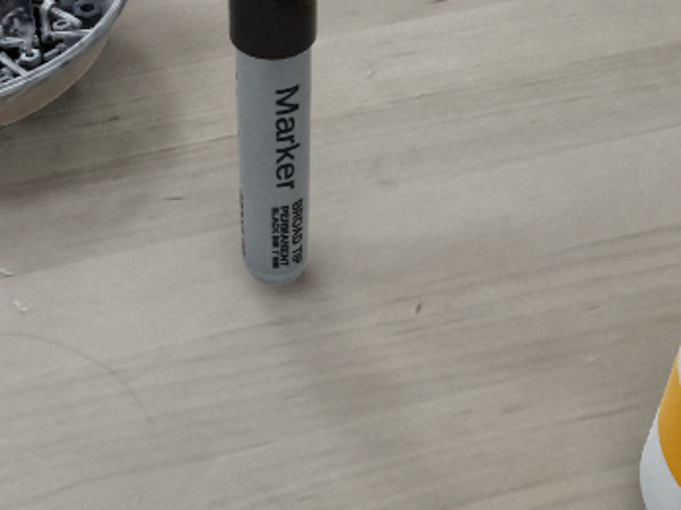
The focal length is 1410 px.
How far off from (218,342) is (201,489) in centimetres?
5.2

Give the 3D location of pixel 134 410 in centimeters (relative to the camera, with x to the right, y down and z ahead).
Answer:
(-5.8, 4.4, 39.5)

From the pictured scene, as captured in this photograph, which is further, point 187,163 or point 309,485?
point 187,163

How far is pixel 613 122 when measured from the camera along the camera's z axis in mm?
488

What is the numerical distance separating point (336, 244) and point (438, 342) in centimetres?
5.0

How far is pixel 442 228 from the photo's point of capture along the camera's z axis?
0.450m

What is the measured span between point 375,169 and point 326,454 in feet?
0.383

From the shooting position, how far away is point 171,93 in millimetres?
493

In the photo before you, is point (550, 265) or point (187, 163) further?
point (187, 163)

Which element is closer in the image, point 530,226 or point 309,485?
point 309,485

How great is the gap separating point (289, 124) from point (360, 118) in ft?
0.352

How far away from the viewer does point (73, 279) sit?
43.0cm

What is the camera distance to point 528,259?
0.441 metres

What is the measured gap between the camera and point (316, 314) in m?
0.423

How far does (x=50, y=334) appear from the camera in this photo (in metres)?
0.414

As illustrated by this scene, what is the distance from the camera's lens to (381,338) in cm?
41.7

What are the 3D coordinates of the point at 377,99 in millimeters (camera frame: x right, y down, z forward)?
(13, -55, 494)
